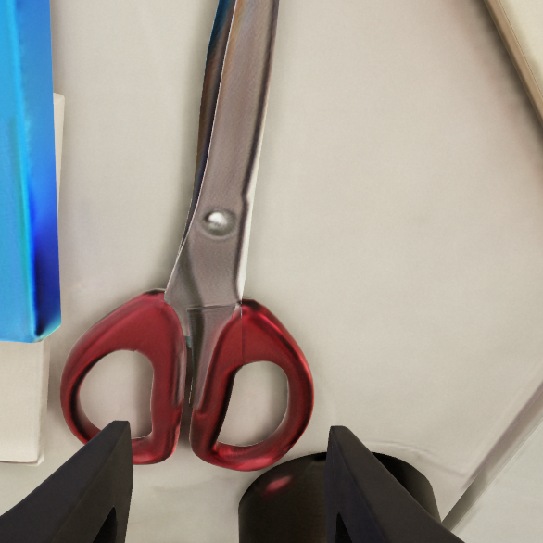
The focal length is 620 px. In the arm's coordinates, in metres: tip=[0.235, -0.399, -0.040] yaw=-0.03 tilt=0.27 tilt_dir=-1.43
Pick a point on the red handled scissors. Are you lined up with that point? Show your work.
Red handled scissors: at (203, 292)
Going straight down, the gripper lands at: (226, 243)
Gap right in the picture ~ -0.006 m
Gap up in the picture ~ -0.017 m
Picture right, in the arm's axes = (cos(yaw), sin(yaw)) = (cos(-0.03), sin(-0.03)) = (1.000, -0.030)
Picture up, in the arm's axes = (-sin(yaw), cos(yaw)) = (0.030, 1.000)
Move = gap right * picture right + gap up * picture up = -0.006 * (1.000, -0.030) + (-0.017) * (0.030, 1.000) = (-0.007, -0.017) m
Target = tip + move = (0.235, -0.399) + (-0.007, -0.017) = (0.228, -0.416) m
Length of the move = sqrt((-0.007)**2 + (-0.017)**2) = 0.018 m
Lined up (within 0.02 m)? 0.018 < 0.02, so yes
